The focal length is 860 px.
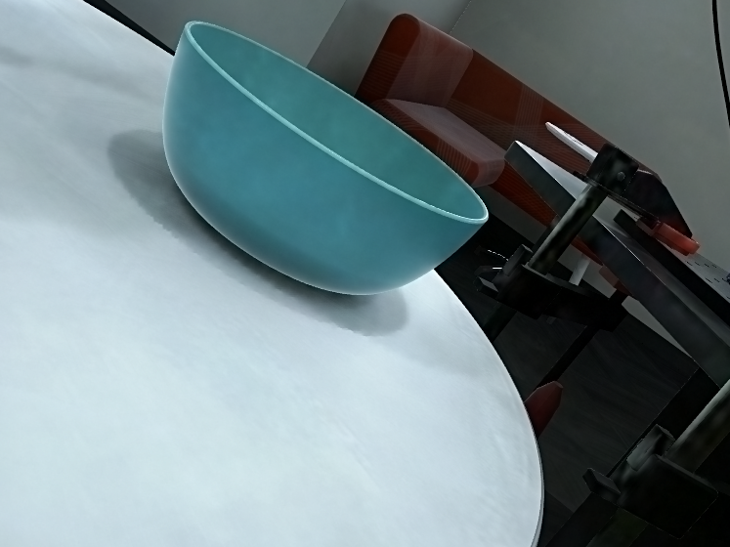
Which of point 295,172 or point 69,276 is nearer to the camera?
point 69,276

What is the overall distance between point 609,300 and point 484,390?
220 millimetres

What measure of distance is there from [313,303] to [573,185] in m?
0.357

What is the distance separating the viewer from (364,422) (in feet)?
1.047

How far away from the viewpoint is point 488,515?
1.029 feet

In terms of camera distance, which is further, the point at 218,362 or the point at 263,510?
the point at 218,362

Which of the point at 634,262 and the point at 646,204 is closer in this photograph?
the point at 634,262

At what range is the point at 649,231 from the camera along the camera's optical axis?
1.893ft

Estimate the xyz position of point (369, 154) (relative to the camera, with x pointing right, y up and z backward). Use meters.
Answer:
(0.003, 0.069, -0.501)

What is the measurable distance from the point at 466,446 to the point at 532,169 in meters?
0.370

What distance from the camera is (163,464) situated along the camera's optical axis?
0.752ft

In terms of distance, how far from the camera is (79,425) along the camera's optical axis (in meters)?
0.223

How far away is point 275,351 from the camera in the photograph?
32.7cm

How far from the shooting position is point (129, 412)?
0.240 meters

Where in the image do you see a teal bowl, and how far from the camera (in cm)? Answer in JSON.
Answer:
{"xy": [256, 163], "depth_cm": 34.9}

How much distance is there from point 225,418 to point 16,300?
72mm

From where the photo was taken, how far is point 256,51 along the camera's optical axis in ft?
1.542

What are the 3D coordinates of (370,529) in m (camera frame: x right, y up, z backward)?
(0.002, -0.078, -0.261)
